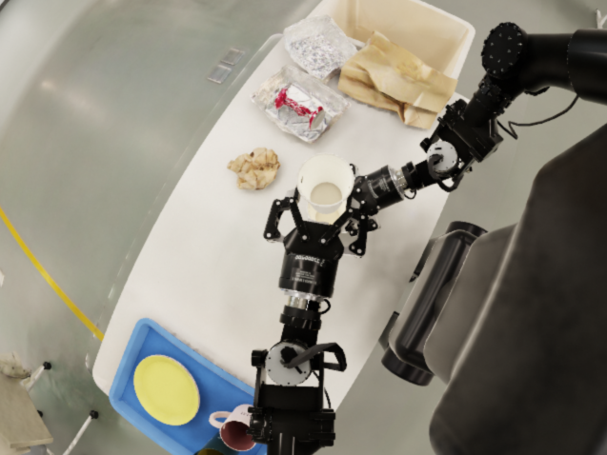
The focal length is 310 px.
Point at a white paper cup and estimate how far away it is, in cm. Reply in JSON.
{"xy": [323, 176], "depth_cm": 49.5}
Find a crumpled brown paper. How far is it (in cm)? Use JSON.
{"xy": [263, 169], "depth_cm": 66.2}
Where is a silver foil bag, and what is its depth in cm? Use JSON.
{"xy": [320, 37], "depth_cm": 76.7}
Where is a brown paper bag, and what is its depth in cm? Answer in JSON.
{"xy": [416, 84], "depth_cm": 68.3}
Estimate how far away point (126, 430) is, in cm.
122.1
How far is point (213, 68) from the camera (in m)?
1.638
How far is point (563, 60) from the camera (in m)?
0.240
